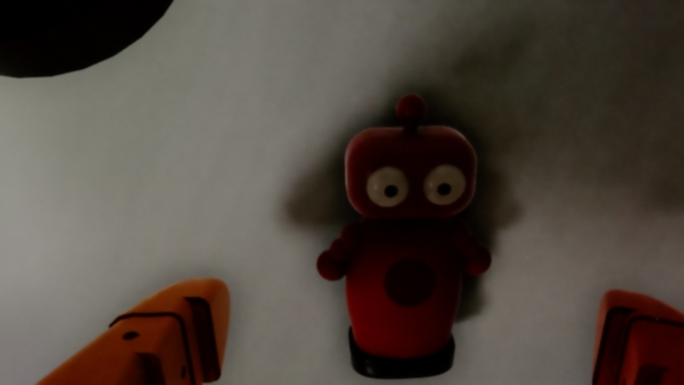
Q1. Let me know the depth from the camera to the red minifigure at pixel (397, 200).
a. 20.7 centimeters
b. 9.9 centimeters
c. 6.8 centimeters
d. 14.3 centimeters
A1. c. 6.8 centimeters

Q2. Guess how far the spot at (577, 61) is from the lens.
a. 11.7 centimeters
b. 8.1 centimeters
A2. b. 8.1 centimeters

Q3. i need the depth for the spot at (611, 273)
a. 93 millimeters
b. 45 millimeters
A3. a. 93 millimeters

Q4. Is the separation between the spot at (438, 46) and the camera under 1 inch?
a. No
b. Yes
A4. a. No

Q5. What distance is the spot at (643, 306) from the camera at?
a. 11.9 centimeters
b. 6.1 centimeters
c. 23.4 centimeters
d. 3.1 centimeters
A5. b. 6.1 centimeters

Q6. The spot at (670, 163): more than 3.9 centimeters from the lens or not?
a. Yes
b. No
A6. a. Yes

